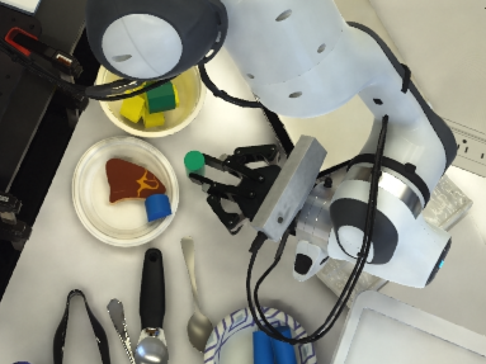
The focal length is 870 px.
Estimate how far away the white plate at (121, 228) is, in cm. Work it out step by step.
True size: about 16.3 cm
Opposite edges: (100, 142), (149, 240)
Apparent size = sqrt((149 - 100)^2 + (240 - 142)^2) = 110 px
Depth = focal length * true size / apparent size = 870 * 16.3 / 110 = 128.9 cm
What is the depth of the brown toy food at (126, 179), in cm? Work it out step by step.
True size: about 6.9 cm
Opposite edges: (107, 182), (156, 176)
Apparent size = sqrt((156 - 107)^2 + (182 - 176)^2) = 49 px
Depth = focal length * true size / apparent size = 870 * 6.9 / 49 = 122.5 cm
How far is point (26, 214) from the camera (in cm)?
191.2
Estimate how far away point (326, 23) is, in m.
0.793
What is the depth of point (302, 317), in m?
1.222
